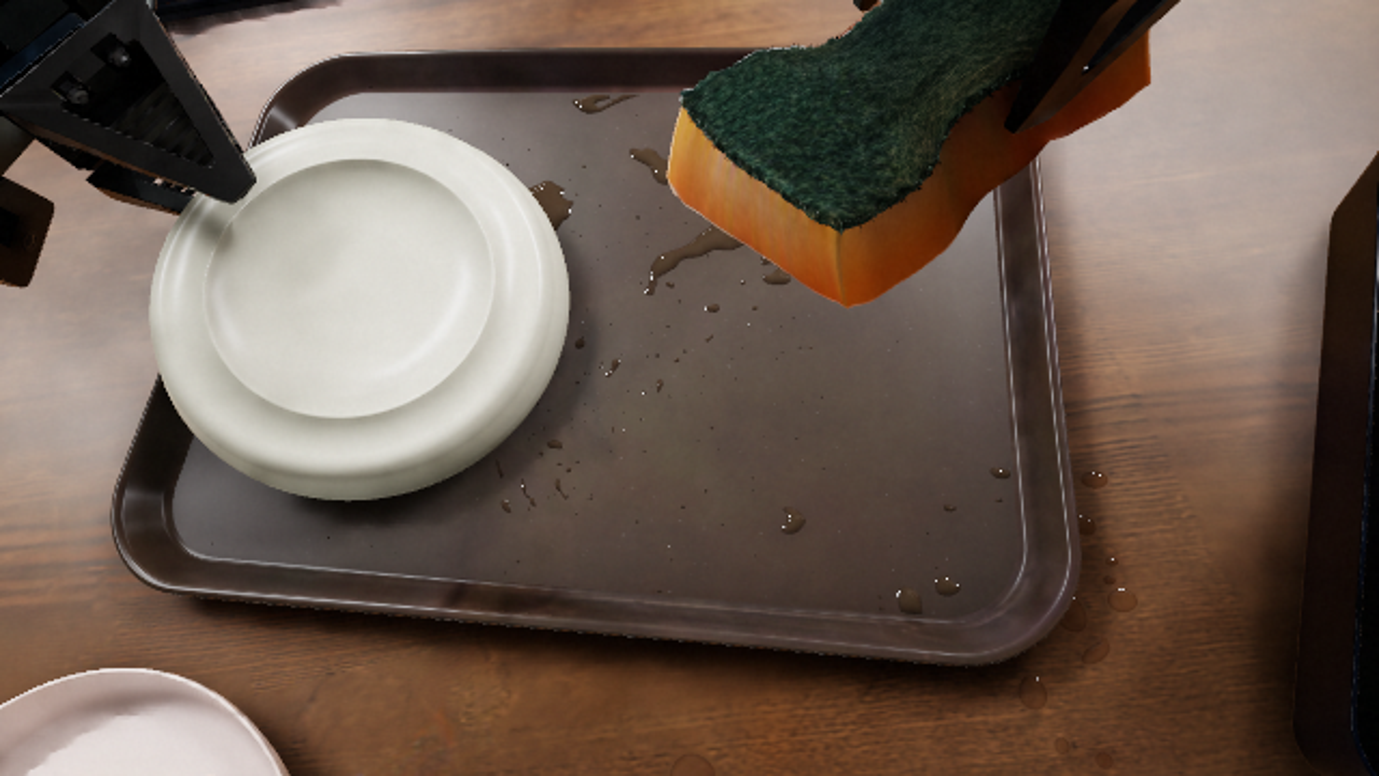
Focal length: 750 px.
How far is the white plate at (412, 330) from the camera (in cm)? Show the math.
Actual size ≈ 17.5 cm
Edge pixels: (149, 309), (568, 309)
Apparent size = 568 - 149 = 419 px
Distance = focal length × actual size / apparent size = 750 × 17.5 / 419 = 31.3 cm
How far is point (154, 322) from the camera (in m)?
0.317
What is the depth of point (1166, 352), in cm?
32.5
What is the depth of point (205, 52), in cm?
46.1
